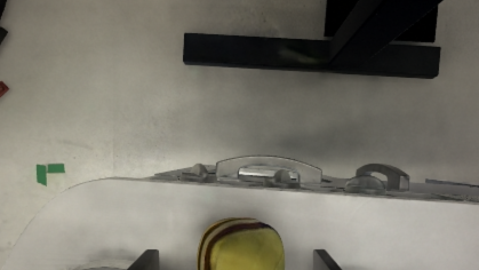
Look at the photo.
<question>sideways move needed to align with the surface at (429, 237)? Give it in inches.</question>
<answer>5 right</answer>
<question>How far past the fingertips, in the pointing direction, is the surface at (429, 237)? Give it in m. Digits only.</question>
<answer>0.02</answer>
